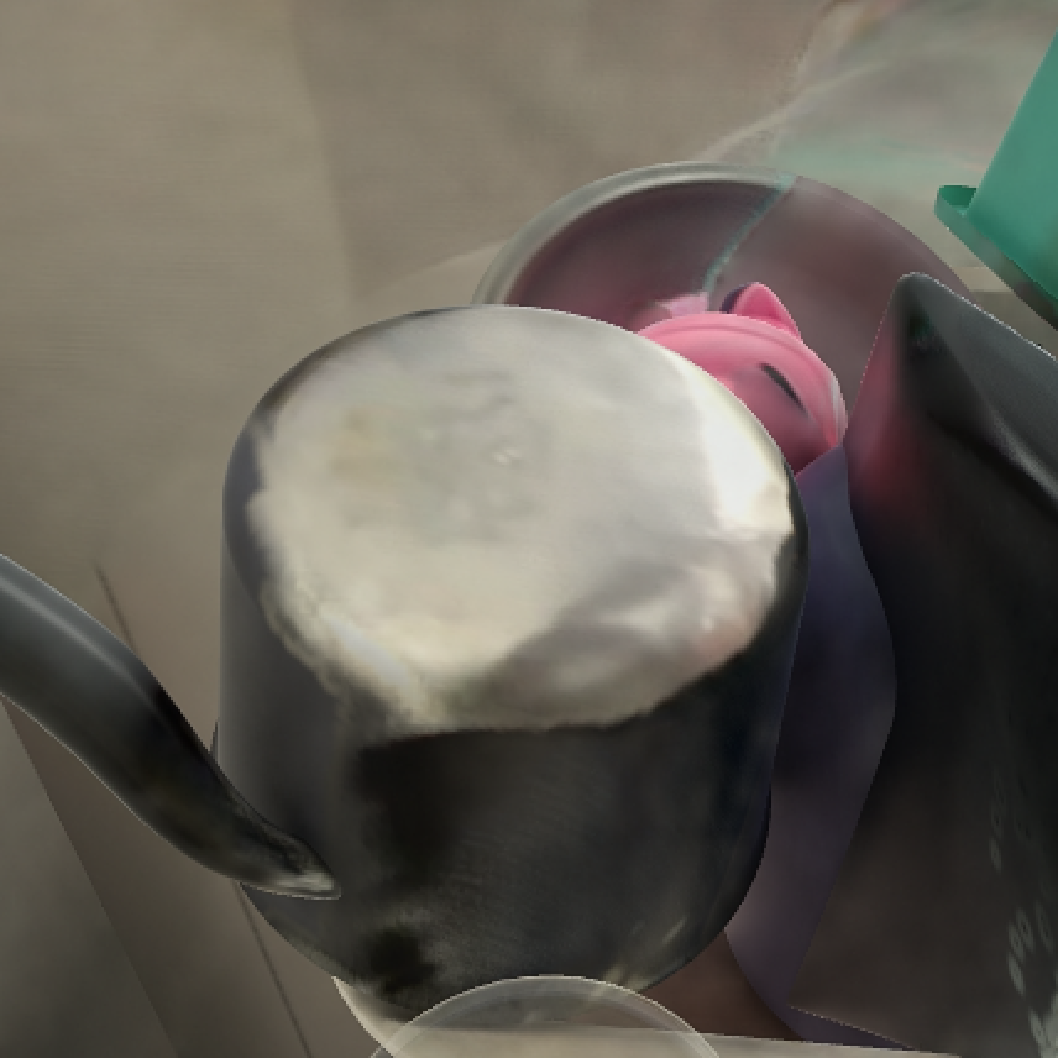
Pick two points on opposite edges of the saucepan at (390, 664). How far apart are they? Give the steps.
Real size ≈ 13.3 cm
Edge pixels: (218, 874), (655, 343)
Size in pixels = √((655 - 218)² + (874 - 343)²) = 688 px
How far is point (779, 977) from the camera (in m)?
0.389
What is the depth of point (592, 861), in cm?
26.2
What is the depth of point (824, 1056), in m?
0.285
